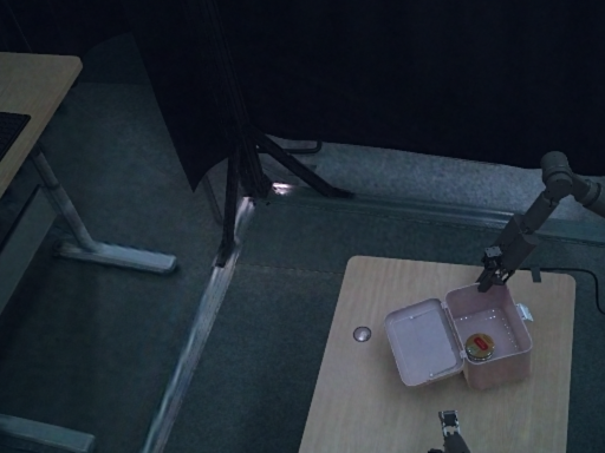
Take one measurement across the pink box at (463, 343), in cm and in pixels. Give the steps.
True span ~ 24.7 cm
Edge pixels: (449, 290), (476, 390)
Apparent span = sqrt((476 - 449)**2 + (390 - 290)**2) = 104 px
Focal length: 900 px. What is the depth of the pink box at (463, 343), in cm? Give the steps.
Depth = focal length * true span / apparent span = 900 * 24.7 / 104 = 213.8 cm
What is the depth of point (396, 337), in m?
2.172
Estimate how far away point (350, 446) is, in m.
2.091
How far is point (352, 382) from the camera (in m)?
2.201
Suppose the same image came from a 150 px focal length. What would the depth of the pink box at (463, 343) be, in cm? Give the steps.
Depth = focal length * true span / apparent span = 150 * 24.7 / 104 = 35.6 cm
